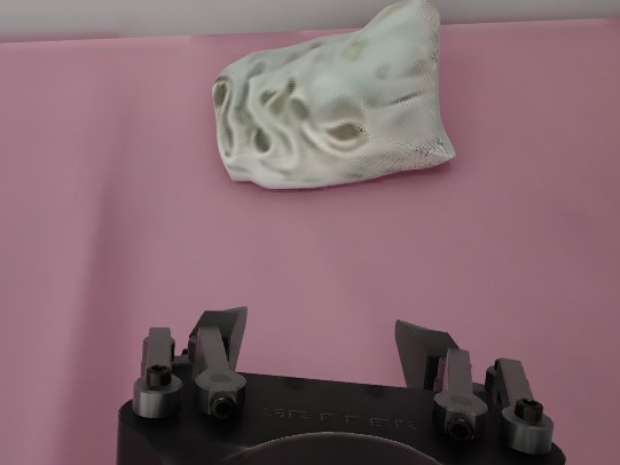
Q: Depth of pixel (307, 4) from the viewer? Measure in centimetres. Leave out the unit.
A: 47.6
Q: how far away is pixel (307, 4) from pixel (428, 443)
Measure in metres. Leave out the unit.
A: 0.433
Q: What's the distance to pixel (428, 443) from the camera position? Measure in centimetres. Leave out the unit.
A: 11.5
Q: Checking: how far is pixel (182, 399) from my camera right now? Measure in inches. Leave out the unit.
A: 4.9
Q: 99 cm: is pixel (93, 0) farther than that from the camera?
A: No
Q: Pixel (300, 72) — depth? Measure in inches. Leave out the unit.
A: 15.5
